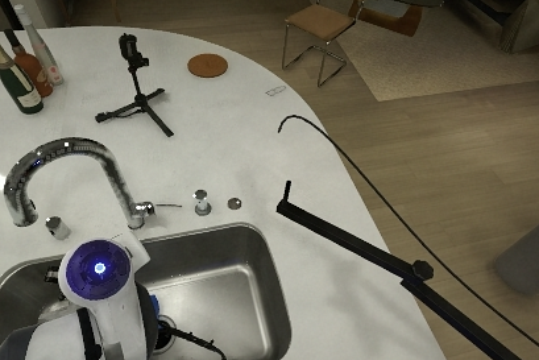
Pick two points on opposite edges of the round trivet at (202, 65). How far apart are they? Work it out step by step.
True size ~ 18.0 cm
Edge pixels: (187, 65), (227, 65)
Apparent size = 227 - 187 = 40 px
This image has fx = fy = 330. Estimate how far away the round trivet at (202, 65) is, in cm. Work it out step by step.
Depth = focal length * true size / apparent size = 330 * 18.0 / 40 = 148.5 cm
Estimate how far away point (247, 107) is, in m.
1.361
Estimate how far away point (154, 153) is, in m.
1.188
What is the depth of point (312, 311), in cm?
87.6
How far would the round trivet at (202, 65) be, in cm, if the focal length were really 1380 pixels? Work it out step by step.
Depth = focal length * true size / apparent size = 1380 * 18.0 / 40 = 621.0 cm
